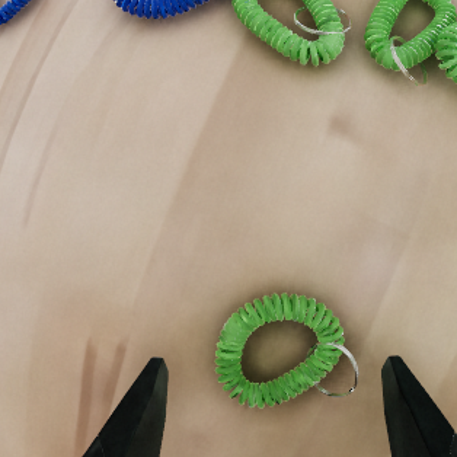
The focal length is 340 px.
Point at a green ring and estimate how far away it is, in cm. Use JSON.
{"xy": [274, 389], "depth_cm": 13.1}
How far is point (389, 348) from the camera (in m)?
0.140
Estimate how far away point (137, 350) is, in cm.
14.1
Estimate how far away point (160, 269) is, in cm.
13.6
